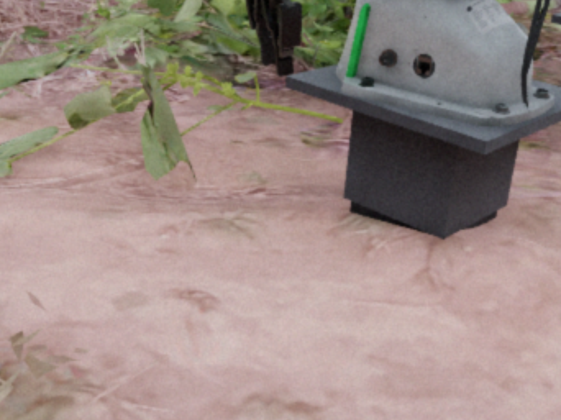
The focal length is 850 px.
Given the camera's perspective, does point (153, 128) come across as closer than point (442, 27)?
No

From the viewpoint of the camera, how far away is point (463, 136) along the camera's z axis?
750 mm

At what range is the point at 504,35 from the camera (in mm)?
797

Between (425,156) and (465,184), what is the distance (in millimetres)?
50

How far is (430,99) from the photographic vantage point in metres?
0.805

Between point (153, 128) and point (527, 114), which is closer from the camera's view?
point (527, 114)

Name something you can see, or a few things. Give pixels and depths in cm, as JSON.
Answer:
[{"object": "green leaf", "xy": [169, 143], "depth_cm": 97.7}, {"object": "green branch", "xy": [191, 82], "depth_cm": 110.8}]

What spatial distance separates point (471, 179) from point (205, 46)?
68.9 centimetres

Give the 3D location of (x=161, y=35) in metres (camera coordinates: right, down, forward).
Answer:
(-0.200, -0.295, 1.450)

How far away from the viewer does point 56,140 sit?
1.046m

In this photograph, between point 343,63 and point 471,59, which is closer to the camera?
point 471,59

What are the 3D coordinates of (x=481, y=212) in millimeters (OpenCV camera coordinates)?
(213, 3, 900)

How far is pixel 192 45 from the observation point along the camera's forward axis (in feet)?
4.643

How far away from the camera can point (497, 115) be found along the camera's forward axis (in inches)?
30.42

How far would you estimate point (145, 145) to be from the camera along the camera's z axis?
948 millimetres

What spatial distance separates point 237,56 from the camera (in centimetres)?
143.3

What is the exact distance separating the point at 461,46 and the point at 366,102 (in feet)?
0.336

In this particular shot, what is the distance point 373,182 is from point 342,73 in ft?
0.392
